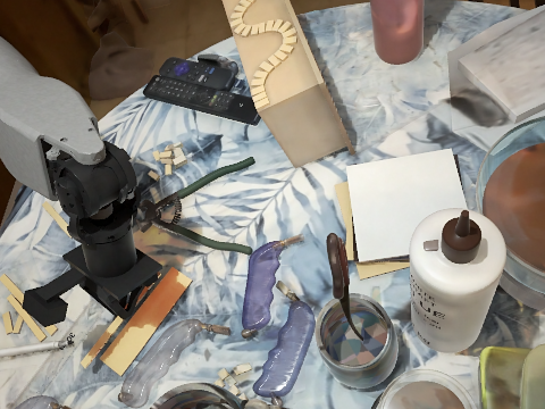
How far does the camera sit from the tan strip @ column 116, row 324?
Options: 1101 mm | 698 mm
698 mm
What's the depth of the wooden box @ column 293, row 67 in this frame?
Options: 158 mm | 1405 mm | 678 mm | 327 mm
678 mm
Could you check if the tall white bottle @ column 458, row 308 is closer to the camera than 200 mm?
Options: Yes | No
No
